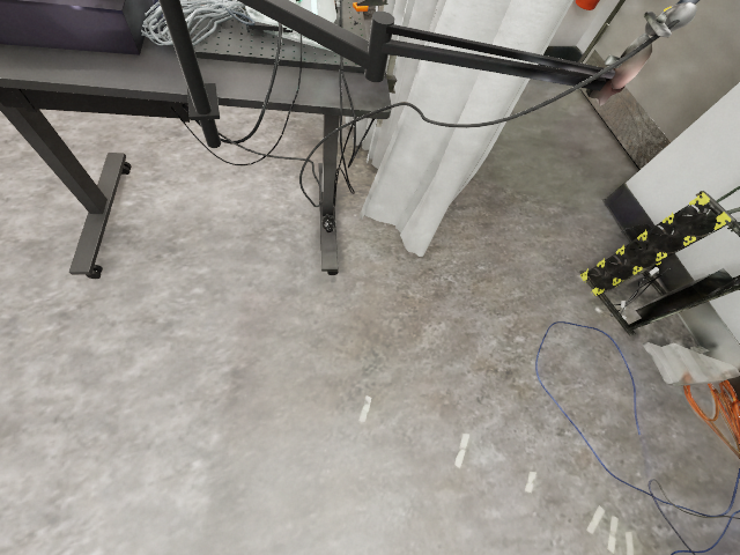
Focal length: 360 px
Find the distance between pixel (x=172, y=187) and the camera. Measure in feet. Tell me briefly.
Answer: Approximately 6 ft.
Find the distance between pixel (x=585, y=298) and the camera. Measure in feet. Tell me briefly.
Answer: Approximately 6 ft.
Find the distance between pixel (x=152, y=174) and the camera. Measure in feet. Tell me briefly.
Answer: Approximately 6 ft.
